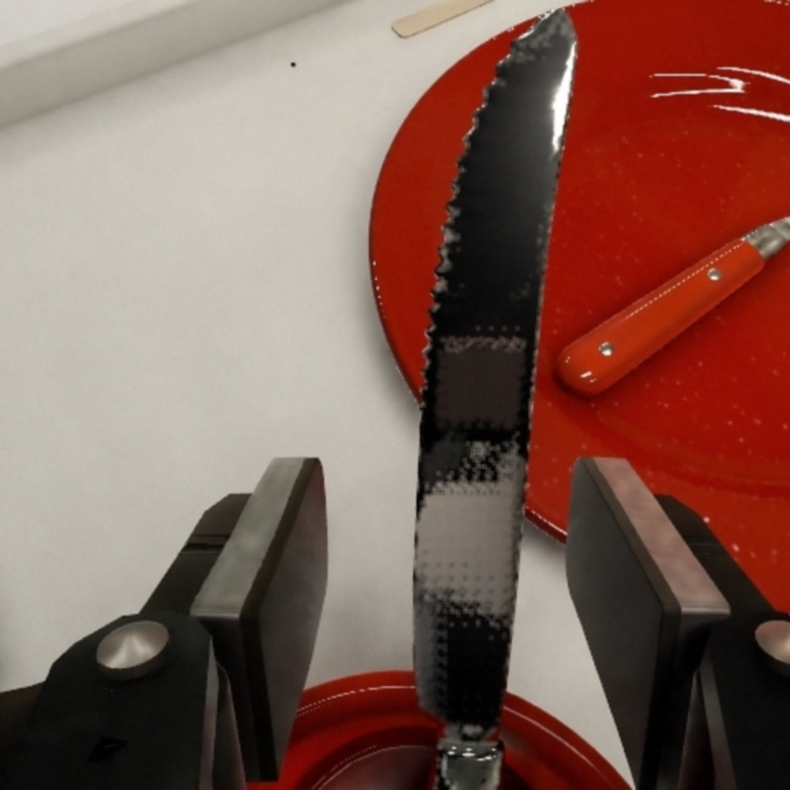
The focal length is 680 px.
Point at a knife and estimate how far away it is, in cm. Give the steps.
Pixel: (484, 474)
Edges: (419, 392), (533, 403)
Span in pixels = sqrt((533 - 419)^2 + (403 - 392)^2) = 115 px
Physical span: about 1.6 cm
Distance from the camera = focal length * physical span / span in pixels = 680 * 1.6 / 115 = 9.5 cm
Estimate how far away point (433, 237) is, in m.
0.236
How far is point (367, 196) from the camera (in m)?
0.267
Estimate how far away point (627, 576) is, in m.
0.072
